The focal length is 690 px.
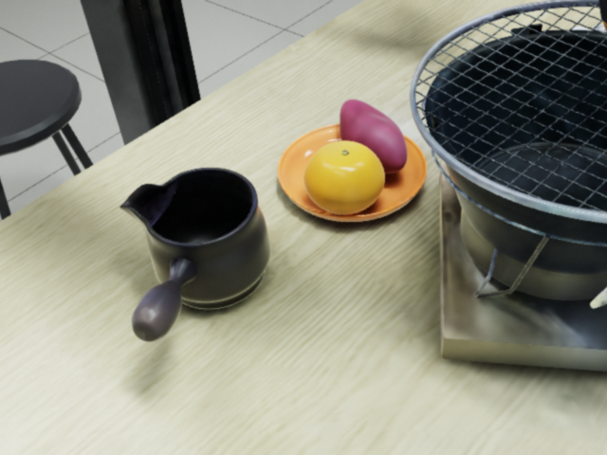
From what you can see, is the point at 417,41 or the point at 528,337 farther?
the point at 417,41

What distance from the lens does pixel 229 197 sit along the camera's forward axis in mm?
640

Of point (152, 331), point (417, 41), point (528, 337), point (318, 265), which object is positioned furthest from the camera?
point (417, 41)

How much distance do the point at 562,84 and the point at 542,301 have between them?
191 millimetres

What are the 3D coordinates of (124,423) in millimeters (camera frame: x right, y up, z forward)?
(-138, -152, 533)

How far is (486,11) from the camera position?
37.76 inches

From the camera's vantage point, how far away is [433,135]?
0.501 m

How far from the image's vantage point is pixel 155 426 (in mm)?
530

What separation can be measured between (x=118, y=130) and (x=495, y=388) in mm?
1763

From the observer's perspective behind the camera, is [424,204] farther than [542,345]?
Yes

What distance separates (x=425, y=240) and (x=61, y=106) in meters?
0.968

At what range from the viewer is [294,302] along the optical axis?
61.0cm

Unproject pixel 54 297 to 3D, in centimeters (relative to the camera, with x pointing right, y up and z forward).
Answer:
(-22.9, -6.4, 63.2)

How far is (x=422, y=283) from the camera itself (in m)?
0.616

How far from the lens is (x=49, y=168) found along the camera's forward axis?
78.02 inches

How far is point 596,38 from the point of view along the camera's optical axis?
1.895 ft

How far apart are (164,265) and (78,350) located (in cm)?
10.6
